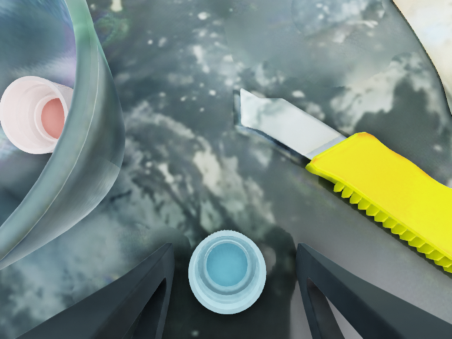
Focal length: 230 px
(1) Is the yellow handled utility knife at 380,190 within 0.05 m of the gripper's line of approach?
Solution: no
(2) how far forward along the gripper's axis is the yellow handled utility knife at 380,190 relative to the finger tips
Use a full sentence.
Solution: Moving straight along its axis, the tool tip reaches the level of the yellow handled utility knife at 380,190 after 0.008 m.
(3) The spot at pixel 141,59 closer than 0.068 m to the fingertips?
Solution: no
